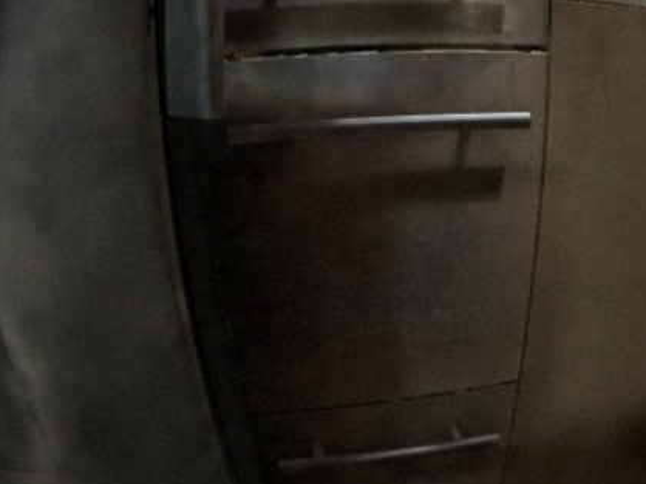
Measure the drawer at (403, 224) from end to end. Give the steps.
Physical size ≈ 24.8 cm
Opposite edges: (216, 237), (537, 216)
Size in the image = √((537 − 216)² + (237 − 216)²) = 322 px
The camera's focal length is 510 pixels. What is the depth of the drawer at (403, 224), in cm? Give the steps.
Distance = focal length × physical size ÷ size in the image = 510 × 24.8 ÷ 322 = 39.3 cm
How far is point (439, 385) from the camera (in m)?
0.43
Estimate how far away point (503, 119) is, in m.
0.33
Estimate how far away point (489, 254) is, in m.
0.40
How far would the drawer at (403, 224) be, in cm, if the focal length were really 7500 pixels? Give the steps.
Distance = focal length × physical size ÷ size in the image = 7500 × 24.8 ÷ 322 = 577.6 cm
